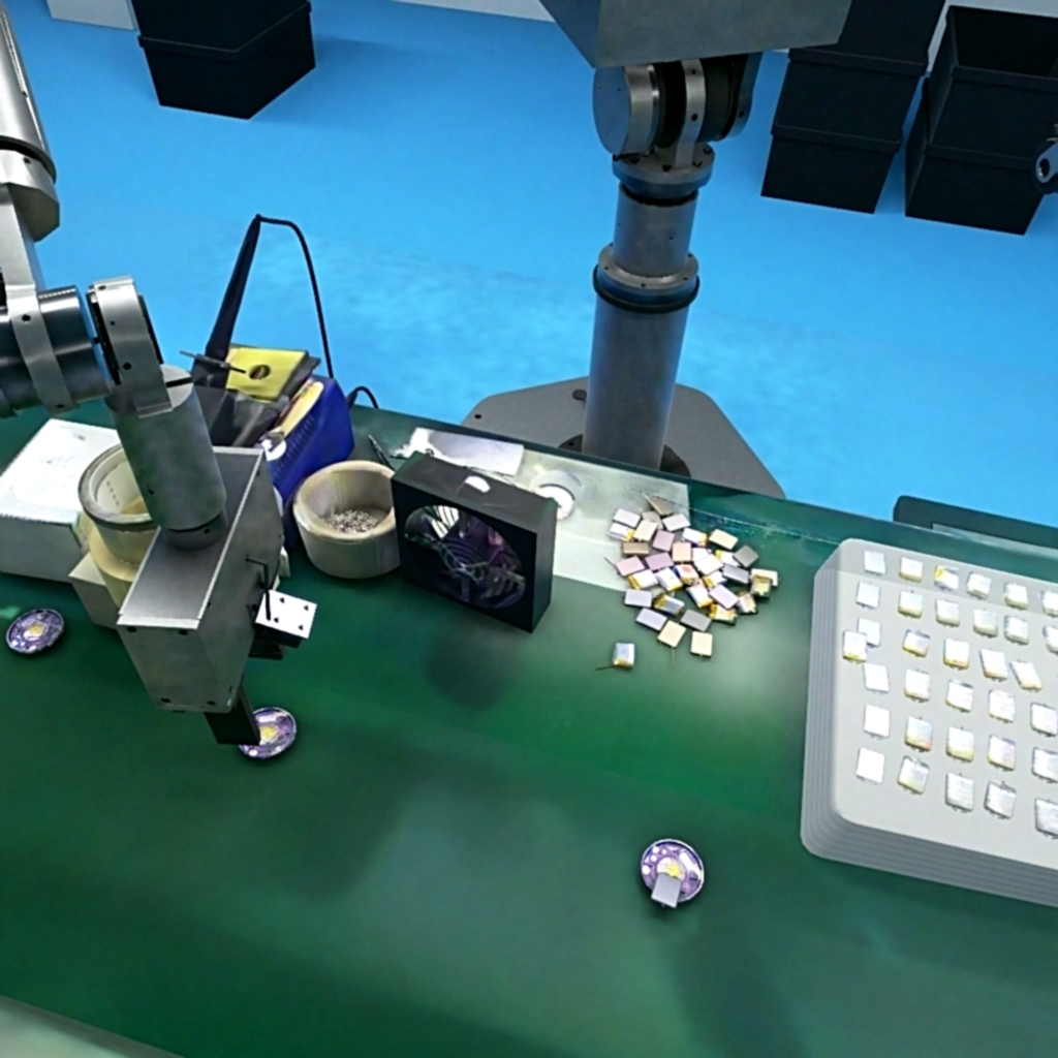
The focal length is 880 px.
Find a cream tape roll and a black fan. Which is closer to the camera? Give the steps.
Cream tape roll: at (130, 523), depth ≈ 61.5 cm
Black fan: at (506, 561), depth ≈ 72.7 cm
Compare the depths: 61.5 < 72.7
Answer: cream tape roll
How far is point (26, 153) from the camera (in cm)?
42.0
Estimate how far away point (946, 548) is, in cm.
83.6
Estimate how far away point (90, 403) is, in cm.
94.5
